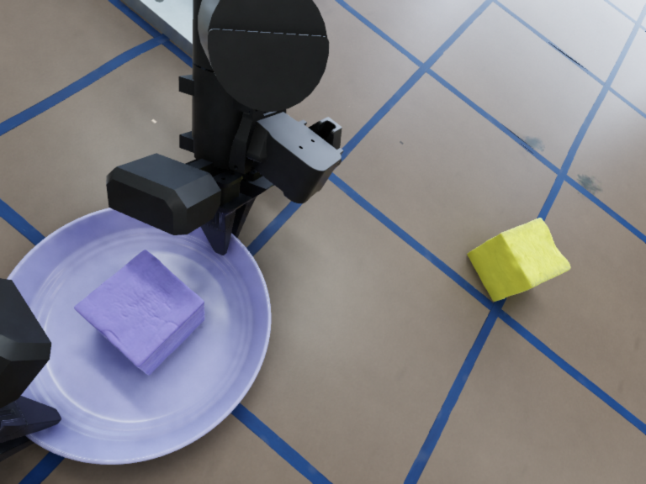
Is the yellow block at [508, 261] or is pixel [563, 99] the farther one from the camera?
Pixel [563, 99].
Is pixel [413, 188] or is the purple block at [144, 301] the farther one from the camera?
Pixel [413, 188].
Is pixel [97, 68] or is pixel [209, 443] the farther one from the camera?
Pixel [97, 68].
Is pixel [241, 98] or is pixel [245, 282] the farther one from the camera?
Pixel [245, 282].
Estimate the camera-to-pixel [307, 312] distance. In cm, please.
37.2 centimetres or so.
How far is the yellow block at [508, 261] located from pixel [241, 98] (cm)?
Best guess: 31.4 centimetres.
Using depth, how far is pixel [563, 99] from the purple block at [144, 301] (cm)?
~64.5 centimetres
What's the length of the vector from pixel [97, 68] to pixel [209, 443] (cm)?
About 38.4 centimetres apart.
